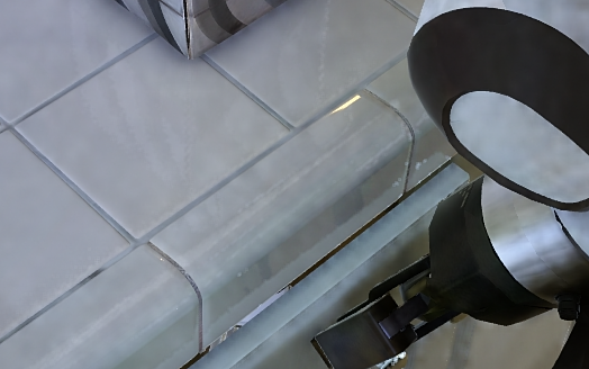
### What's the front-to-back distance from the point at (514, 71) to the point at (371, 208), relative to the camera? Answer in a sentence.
The additional distance from the camera to the point at (371, 208), beyond the point at (514, 71), is 264 millimeters.

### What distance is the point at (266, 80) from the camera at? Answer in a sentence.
From the viewpoint of this photo, the point at (266, 80) is 786 millimeters away.

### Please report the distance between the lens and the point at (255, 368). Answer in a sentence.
In camera coordinates, the point at (255, 368) has a depth of 760 millimeters.

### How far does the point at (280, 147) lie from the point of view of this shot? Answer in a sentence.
In this image, the depth of the point at (280, 147) is roughly 755 millimeters.

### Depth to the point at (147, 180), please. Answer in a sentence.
Along the camera's viewing axis, the point at (147, 180) is 738 millimeters out.

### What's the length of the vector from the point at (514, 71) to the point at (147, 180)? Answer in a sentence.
A string stretched from the point at (514, 71) to the point at (147, 180) would measure 267 millimeters.

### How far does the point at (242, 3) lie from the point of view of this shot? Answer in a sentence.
In camera coordinates, the point at (242, 3) has a depth of 790 millimeters.

